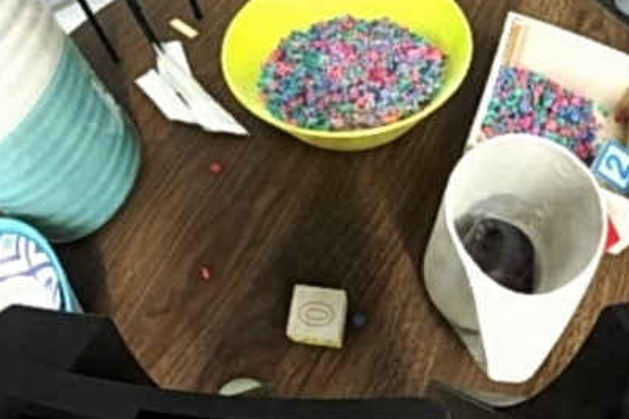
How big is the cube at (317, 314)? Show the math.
Physical size ~ 3.2 cm
Edge pixels: (313, 343), (321, 288)
Size in pixels = sqrt((321 - 313)**2 + (343 - 288)**2) = 56 px
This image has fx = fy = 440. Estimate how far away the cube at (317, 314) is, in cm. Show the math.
Depth = focal length * physical size / size in pixels = 440 * 3.2 / 56 = 25.1 cm
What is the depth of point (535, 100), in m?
0.313
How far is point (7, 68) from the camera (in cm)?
19.3
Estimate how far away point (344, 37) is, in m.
0.350
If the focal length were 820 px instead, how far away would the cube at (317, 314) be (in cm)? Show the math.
Depth = focal length * physical size / size in pixels = 820 * 3.2 / 56 = 46.9 cm
